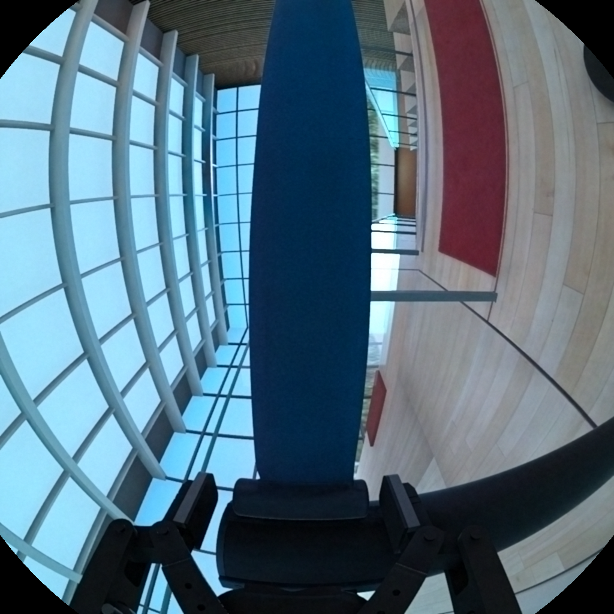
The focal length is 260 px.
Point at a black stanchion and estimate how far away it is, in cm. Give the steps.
Position in the image: (291, 417)
Edge pixels: (248, 259), (371, 260)
Size in pixels = √((371 - 248)² + (260 - 259)²) = 123 px
Real size ≈ 4.7 cm
Distance = focal length × real size / size in pixels = 260 × 4.7 / 123 = 9.9 cm
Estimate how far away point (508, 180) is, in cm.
79.8
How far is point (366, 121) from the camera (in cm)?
9.2
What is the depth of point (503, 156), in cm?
78.2
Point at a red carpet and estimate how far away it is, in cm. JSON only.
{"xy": [472, 161], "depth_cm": 102.3}
